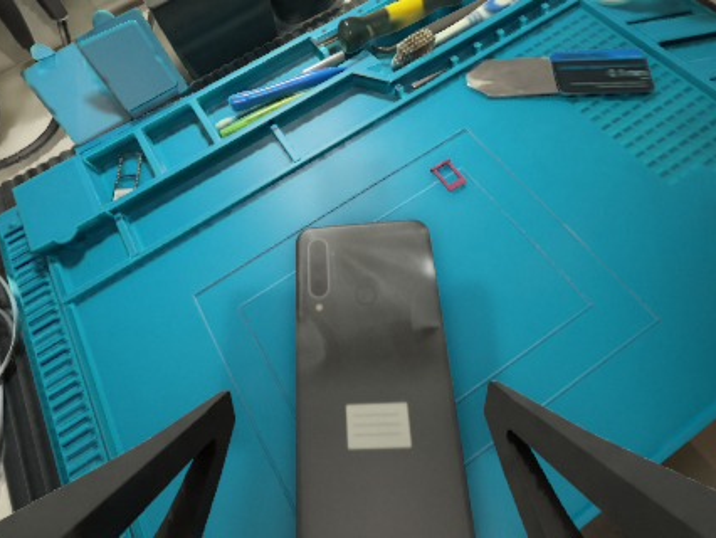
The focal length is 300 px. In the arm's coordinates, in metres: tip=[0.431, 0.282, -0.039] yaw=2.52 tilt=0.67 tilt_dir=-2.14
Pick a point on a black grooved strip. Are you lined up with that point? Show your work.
Black grooved strip: at (42, 476)
Going straight down, the gripper lands at: (359, 390)
Error right in the picture ≈ -0.164 m
Error up in the picture ≈ -0.041 m
Picture right, in the arm's axes = (cos(yaw), sin(yaw)) = (cos(2.52), sin(2.52)) = (-0.813, 0.582)
Picture up, in the arm's axes = (-sin(yaw), cos(yaw)) = (-0.582, -0.813)
Move = error right · picture right + error up · picture up = -0.164 · (-0.813, 0.582) + (-0.041) · (-0.582, -0.813) = (0.157, -0.062) m
Goal = tip + move = (0.431, 0.282) + (0.157, -0.062) = (0.588, 0.220) m
Length of the move = √(0.157² + (-0.062)²) = 0.169 m
Lined up (within 0.02 m)? 0.169 ≥ 0.02, so no
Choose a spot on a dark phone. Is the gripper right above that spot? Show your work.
Dark phone: at (360, 369)
Going straight down, the gripper lands at: (359, 390)
Error right in the picture ≈ 0.000 m
Error up in the picture ≈ 0.010 m
Picture right, in the arm's axes = (cos(yaw), sin(yaw)) = (cos(2.52), sin(2.52)) = (-0.813, 0.582)
Picture up, in the arm's axes = (-sin(yaw), cos(yaw)) = (-0.582, -0.813)
Move = error right · picture right + error up · picture up = 0.000 · (-0.813, 0.582) + 0.010 · (-0.582, -0.813) = (-0.006, -0.008) m
Goal = tip + move = (0.431, 0.282) + (-0.006, -0.008) = (0.425, 0.274) m
Length of the move = √((-0.006)² + (-0.008)²) = 0.010 m
Lined up (within 0.02 m)? 0.010 < 0.02, so yes
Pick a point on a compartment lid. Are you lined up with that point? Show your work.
Compartment lid: at (136, 52)
Going straight down, the gripper lands at: (359, 390)
Error right in the picture ≈ -0.134 m
Error up in the picture ≈ 0.201 m
Picture right, in the arm's axes = (cos(yaw), sin(yaw)) = (cos(2.52), sin(2.52)) = (-0.813, 0.582)
Picture up, in the arm's axes = (-sin(yaw), cos(yaw)) = (-0.582, -0.813)
Move = error right · picture right + error up · picture up = -0.134 · (-0.813, 0.582) + 0.201 · (-0.582, -0.813) = (-0.008, -0.241) m
Goal = tip + move = (0.431, 0.282) + (-0.008, -0.241) = (0.423, 0.041) m
Length of the move = √((-0.008)² + (-0.241)²) = 0.241 m
Lined up (within 0.02 m)? 0.241 ≥ 0.02, so no
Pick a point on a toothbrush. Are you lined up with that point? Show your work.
Toothbrush: at (488, 9)
Going straight down, the gripper lands at: (359, 390)
Error right in the picture ≈ 0.096 m
Error up in the picture ≈ 0.247 m
Picture right, in the arm's axes = (cos(yaw), sin(yaw)) = (cos(2.52), sin(2.52)) = (-0.813, 0.582)
Picture up, in the arm's axes = (-sin(yaw), cos(yaw)) = (-0.582, -0.813)
Move = error right · picture right + error up · picture up = 0.096 · (-0.813, 0.582) + 0.247 · (-0.582, -0.813) = (-0.222, -0.145) m
Goal = tip + move = (0.431, 0.282) + (-0.222, -0.145) = (0.209, 0.137) m
Length of the move = √((-0.222)² + (-0.145)²) = 0.265 m
Lined up (within 0.02 m)? 0.265 ≥ 0.02, so no
